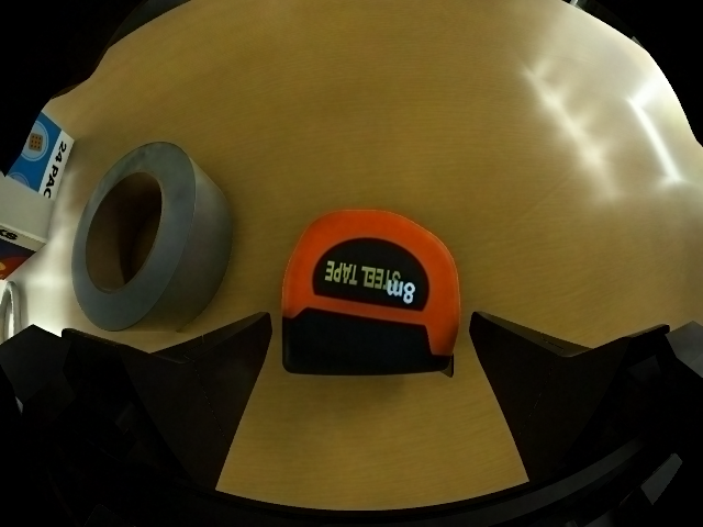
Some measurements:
For this image, is the camera closer to point (250, 157) or not, when compared with point (355, 424)?
1) Yes
2) No
2
Between point (579, 242) and point (367, 278), which is further from where the shot was taken?
1) point (579, 242)
2) point (367, 278)
1
Point (467, 202) is how far from the camera?
1) 4.4in
2) 2.9in
3) 6.6in
3
Camera distance of point (400, 376)?
1) 11.5in
2) 23.3in
3) 47.1in
4) 5.7in
4
I need to know: is point (264, 259) over 15in from the camera?
1) No
2) Yes
1
Work out how far point (250, 157) is from point (467, 202).
1) 1.0in
2) 6.3in
3) 3.4in
4) 1.9in
2
